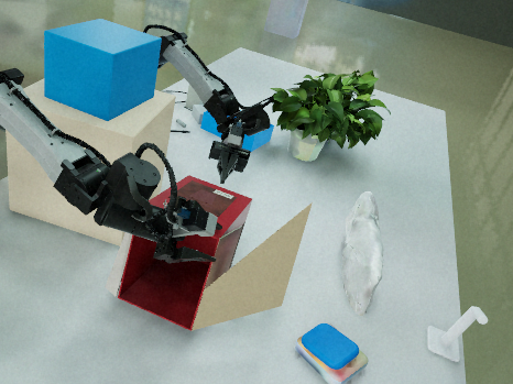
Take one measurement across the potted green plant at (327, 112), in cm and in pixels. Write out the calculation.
True size ≈ 36.8 cm
Endpoints: (278, 126), (377, 99)
Apparent size = √((377 - 278)² + (126 - 99)²) = 103 px
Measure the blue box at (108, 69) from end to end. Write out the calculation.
True size ≈ 25.4 cm
Endpoints: (44, 61), (156, 76)
Apparent size = √((156 - 44)² + (76 - 61)²) = 113 px
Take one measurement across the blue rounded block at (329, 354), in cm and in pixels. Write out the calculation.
True size ≈ 9.3 cm
Endpoints: (314, 370), (347, 337)
Apparent size = √((347 - 314)² + (370 - 337)²) = 47 px
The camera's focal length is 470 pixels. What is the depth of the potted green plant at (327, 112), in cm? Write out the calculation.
Distance = focal length × true size / apparent size = 470 × 36.8 / 103 = 167.9 cm
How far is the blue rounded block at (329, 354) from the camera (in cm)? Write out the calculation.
Distance = focal length × true size / apparent size = 470 × 9.3 / 47 = 93.0 cm
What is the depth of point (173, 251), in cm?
77.9
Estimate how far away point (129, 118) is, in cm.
104.6
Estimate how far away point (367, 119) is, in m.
1.58
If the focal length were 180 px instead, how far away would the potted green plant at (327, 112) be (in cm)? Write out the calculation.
Distance = focal length × true size / apparent size = 180 × 36.8 / 103 = 64.3 cm
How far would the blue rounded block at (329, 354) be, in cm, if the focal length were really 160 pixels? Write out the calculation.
Distance = focal length × true size / apparent size = 160 × 9.3 / 47 = 31.7 cm
